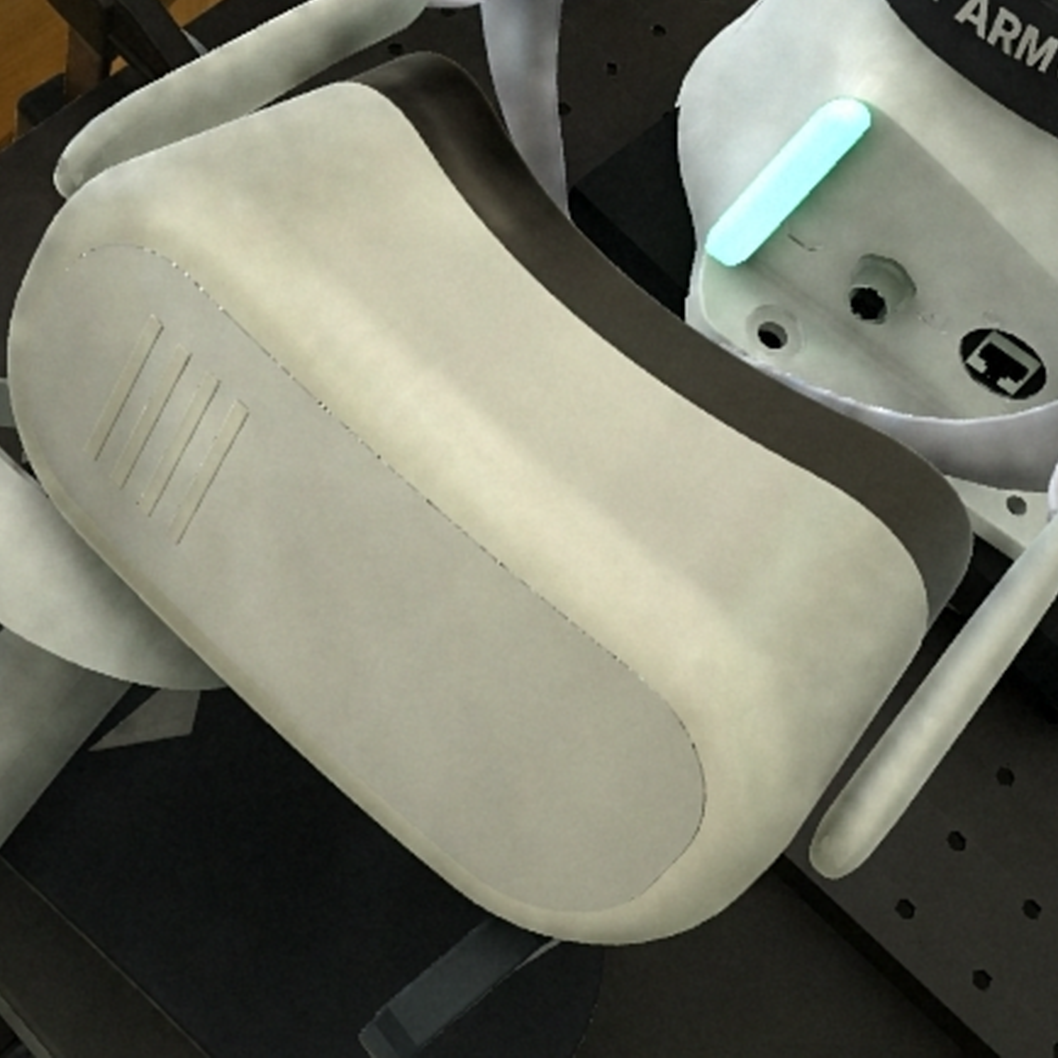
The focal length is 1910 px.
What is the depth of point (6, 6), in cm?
71.2
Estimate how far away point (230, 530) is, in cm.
32.3
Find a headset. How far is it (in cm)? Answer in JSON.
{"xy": [598, 713], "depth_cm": 29.9}
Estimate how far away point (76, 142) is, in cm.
34.6
